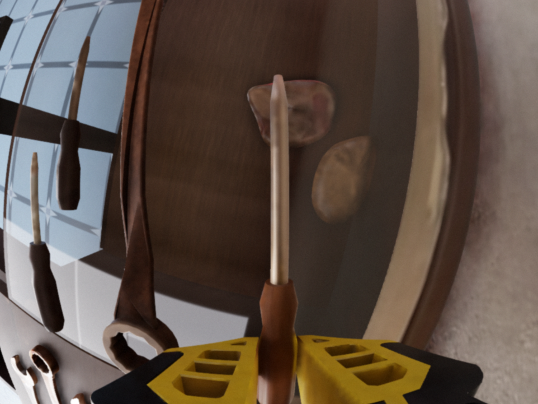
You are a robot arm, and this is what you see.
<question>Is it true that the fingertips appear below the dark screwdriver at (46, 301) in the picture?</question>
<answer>yes</answer>
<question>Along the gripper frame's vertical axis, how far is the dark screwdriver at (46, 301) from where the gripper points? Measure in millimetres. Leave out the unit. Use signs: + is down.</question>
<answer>18</answer>
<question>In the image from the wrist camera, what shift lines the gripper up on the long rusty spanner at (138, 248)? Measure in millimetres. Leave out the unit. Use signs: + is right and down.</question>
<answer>(-70, -29)</answer>
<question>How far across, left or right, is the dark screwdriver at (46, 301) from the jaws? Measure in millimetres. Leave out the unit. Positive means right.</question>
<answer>-148</answer>
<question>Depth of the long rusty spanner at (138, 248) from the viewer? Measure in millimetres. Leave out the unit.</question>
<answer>121</answer>
